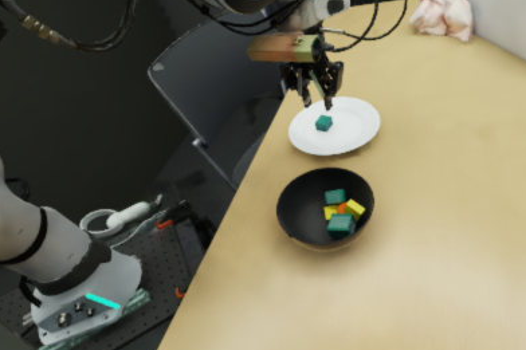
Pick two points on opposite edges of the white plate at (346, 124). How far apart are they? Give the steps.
True size: about 22.6 cm
Edges: (288, 136), (379, 116)
Size in pixels = sqrt((379 - 288)^2 + (136 - 116)^2) = 93 px
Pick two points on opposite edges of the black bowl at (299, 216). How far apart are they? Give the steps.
True size: about 17.3 cm
Edges: (276, 209), (373, 209)
Size in pixels = 373 - 276 = 97 px
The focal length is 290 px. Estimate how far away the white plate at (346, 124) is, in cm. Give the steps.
Depth = focal length * true size / size in pixels = 290 * 22.6 / 93 = 70.5 cm
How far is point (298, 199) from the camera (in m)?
0.587
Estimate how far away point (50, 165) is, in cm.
171.1
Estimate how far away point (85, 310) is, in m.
0.582
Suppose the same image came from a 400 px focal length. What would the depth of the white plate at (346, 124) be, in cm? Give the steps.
Depth = focal length * true size / size in pixels = 400 * 22.6 / 93 = 97.2 cm
